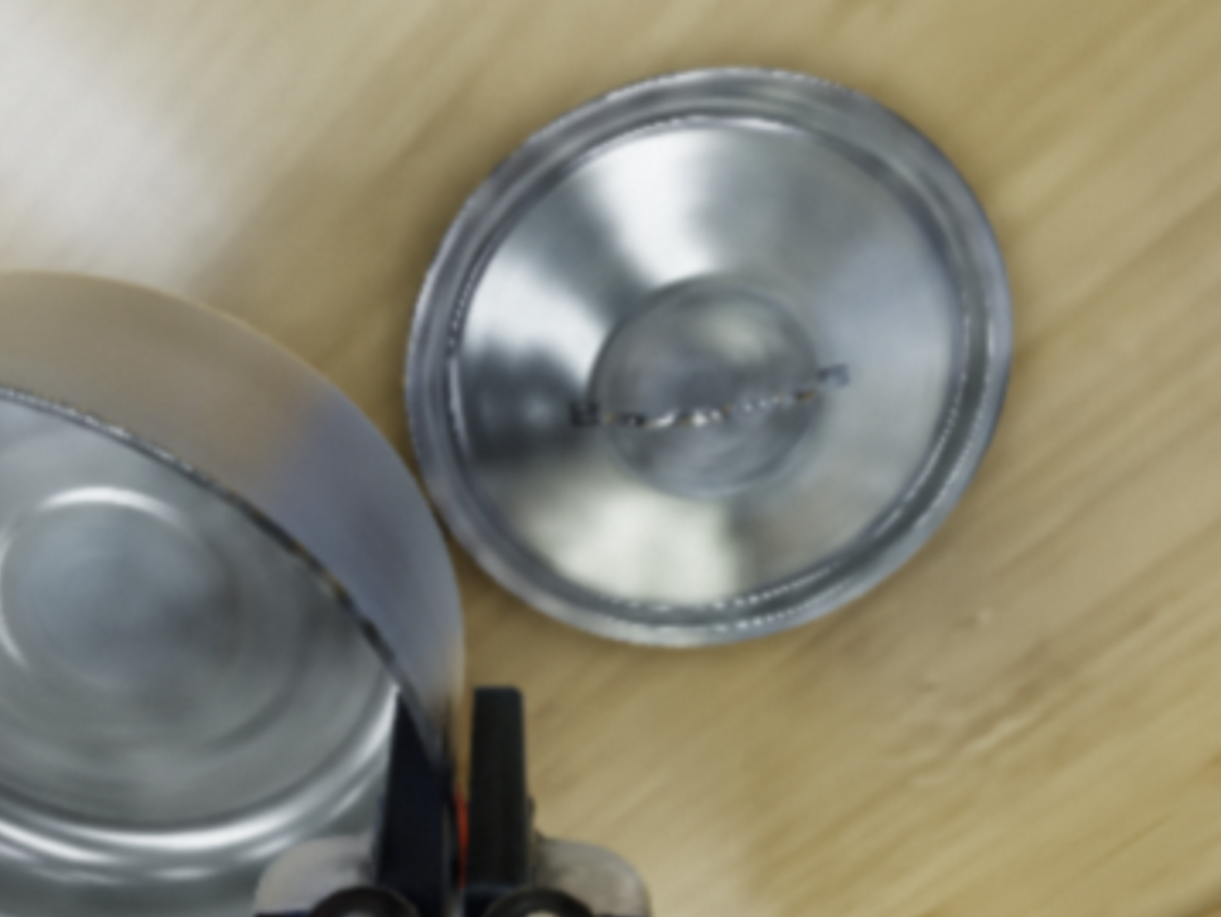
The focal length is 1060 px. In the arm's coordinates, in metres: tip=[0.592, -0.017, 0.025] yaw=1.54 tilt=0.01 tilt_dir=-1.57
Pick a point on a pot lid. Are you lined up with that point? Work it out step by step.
Pot lid: at (752, 431)
Where the gripper would land: (478, 473)
Error right in the picture ≈ 0.057 m
Error up in the picture ≈ 0.010 m
Picture right, in the arm's axes = (cos(yaw), sin(yaw)) = (cos(1.54), sin(1.54)) = (0.031, 1.000)
Picture up, in the arm's axes = (-sin(yaw), cos(yaw)) = (-1.000, 0.031)
Move = error right · picture right + error up · picture up = 0.057 · (0.031, 1.000) + 0.010 · (-1.000, 0.031) = (-0.008, 0.057) m
Target = tip + move = (0.592, -0.017) + (-0.008, 0.057) = (0.584, 0.040) m
Distance to move = √((-0.008)² + 0.057²) = 0.058 m
Lined up (within 0.02 m)? 0.058 ≥ 0.02, so no
